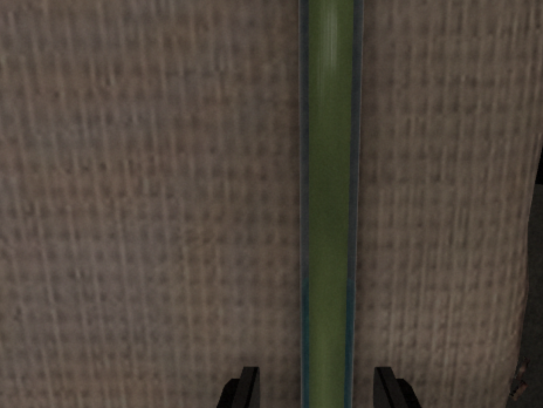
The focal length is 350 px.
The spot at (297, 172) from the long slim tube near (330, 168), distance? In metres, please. 0.033 metres
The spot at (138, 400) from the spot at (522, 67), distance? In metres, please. 0.270 metres
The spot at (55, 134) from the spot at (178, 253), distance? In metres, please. 0.082 metres
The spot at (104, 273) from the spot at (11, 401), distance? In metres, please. 0.099 metres
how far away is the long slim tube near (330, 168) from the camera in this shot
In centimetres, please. 14.7 centimetres
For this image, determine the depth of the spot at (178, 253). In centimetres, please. 18.8 centimetres
